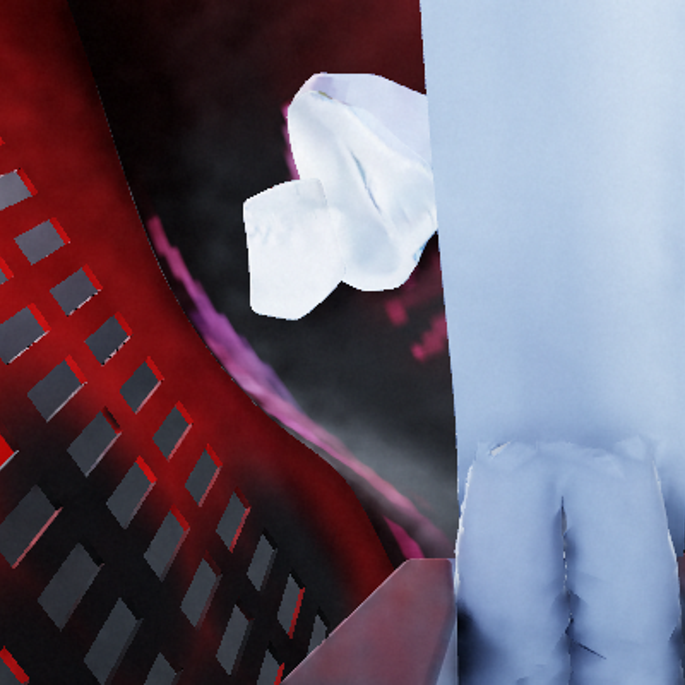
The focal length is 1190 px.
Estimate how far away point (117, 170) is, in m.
0.53
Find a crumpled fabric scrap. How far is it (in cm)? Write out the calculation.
Location: (375, 156)
Endpoints: (328, 74), (345, 282)
Apparent size = √((345 - 328)² + (282 - 74)²) = 209 px
True size ≈ 7.1 cm
Distance = focal length × true size / apparent size = 1190 × 7.1 / 209 = 40.4 cm
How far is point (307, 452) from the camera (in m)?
0.58
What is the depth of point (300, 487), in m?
0.55
